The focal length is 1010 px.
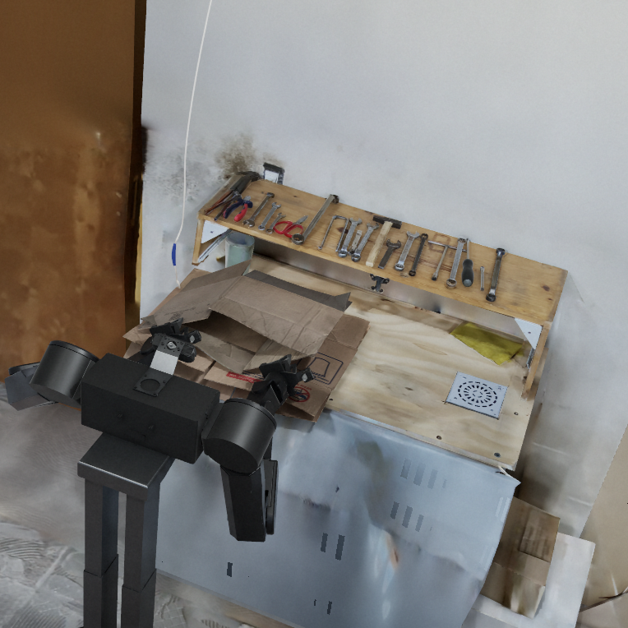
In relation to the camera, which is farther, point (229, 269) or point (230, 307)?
point (229, 269)

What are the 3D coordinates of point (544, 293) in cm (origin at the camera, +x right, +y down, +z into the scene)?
(64.1, -5.6, 280.5)

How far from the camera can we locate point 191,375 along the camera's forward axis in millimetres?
2776

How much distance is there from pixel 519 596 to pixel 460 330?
2.631 feet

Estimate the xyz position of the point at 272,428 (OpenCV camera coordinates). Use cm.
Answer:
(-8.4, 23.2, 204.0)

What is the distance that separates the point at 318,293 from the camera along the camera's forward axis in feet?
9.641

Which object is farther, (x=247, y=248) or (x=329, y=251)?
(x=247, y=248)

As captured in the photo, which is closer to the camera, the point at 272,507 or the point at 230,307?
the point at 272,507

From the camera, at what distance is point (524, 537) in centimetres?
304.9

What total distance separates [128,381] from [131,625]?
590 mm

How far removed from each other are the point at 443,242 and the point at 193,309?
76.7cm

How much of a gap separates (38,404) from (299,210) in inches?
42.04

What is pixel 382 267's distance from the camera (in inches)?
110.10

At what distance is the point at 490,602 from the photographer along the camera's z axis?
3.017m

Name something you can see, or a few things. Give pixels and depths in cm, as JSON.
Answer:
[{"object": "light grey slotted plate", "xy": [461, 387], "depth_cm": 285.8}, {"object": "long ring spanner", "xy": [302, 237], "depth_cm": 282.1}, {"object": "yellow cloth", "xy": [483, 339], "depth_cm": 304.9}]

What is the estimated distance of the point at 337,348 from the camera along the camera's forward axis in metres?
2.904

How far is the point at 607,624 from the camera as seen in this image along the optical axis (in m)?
3.423

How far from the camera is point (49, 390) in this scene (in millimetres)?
2081
